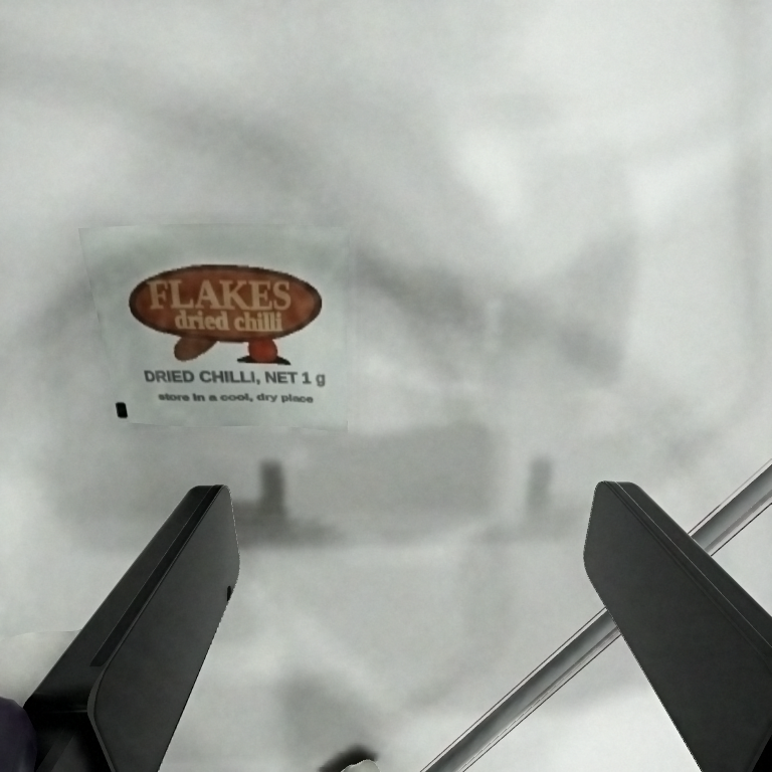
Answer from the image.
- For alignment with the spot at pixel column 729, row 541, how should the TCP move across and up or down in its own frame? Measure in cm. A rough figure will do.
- 10cm right, 3cm down
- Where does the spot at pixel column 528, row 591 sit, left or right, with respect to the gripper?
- Right
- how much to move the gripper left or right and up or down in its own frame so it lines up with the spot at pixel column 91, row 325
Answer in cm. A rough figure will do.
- 8cm left, 3cm up
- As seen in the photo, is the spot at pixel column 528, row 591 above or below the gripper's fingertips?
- Below
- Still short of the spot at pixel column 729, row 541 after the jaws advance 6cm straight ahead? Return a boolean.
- False
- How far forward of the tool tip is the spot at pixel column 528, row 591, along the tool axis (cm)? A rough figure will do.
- 3cm
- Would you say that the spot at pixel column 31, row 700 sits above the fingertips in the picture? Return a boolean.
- False
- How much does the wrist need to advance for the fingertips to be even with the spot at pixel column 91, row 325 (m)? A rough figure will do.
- 0.03m
